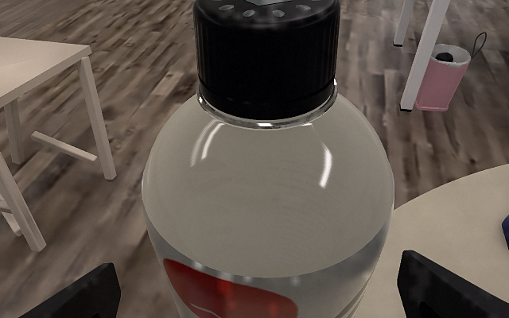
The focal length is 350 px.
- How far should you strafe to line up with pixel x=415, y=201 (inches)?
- From here, 5.8in right.
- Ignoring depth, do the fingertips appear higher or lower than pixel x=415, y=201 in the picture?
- The fingertips are lower in the picture.
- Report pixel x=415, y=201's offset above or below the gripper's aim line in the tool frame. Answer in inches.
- The up/down move of the end effector in its own frame that lines it up with pixel x=415, y=201 is 3.8in down.
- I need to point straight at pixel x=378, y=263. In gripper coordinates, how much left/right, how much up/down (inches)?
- It's 3.8in right and 4.5in down in the gripper's frame.
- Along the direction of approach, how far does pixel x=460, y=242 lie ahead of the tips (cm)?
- Something like 14.5cm.
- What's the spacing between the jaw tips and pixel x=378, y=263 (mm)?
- Something like 197mm.
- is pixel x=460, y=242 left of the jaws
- No
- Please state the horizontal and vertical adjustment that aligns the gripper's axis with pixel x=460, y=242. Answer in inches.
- The gripper should go 6.7in right and 4.3in down.
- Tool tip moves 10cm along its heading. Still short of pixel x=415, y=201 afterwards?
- Yes
